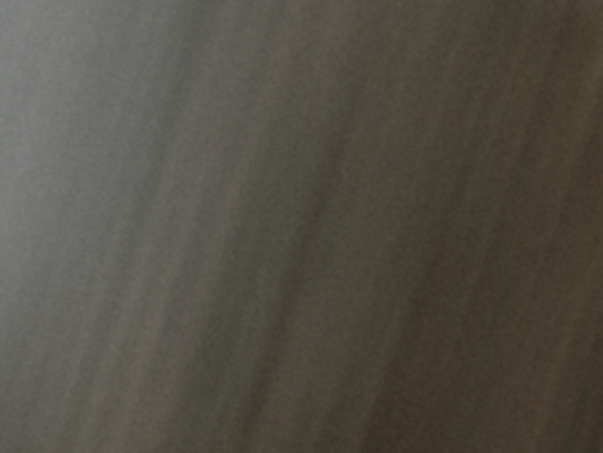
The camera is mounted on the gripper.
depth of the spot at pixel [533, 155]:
297mm
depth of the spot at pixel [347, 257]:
301mm
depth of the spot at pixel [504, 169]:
297mm
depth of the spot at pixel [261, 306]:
304mm
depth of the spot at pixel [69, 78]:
308mm
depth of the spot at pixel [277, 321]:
303mm
